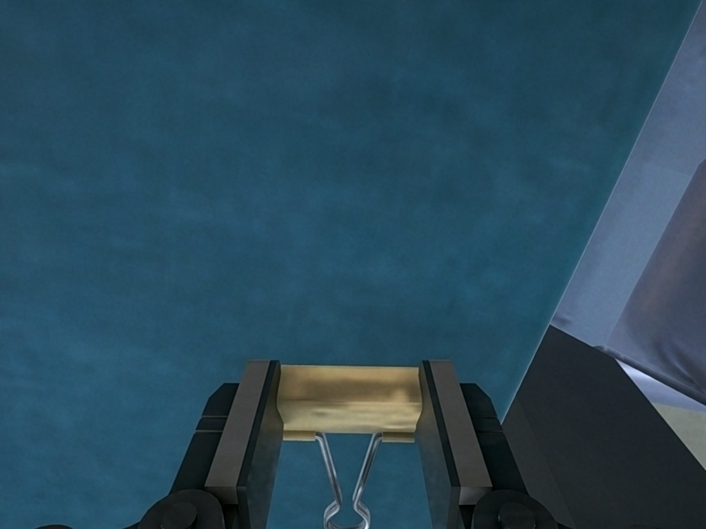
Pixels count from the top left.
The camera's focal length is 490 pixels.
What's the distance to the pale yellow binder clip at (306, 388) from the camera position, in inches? 4 inches
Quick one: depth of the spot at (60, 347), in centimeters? 17 centimeters
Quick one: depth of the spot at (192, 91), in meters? 0.14 meters
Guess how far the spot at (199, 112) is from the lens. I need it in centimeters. 14 centimeters
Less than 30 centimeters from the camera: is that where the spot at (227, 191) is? Yes
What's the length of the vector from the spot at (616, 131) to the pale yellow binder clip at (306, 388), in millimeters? 113 millimeters
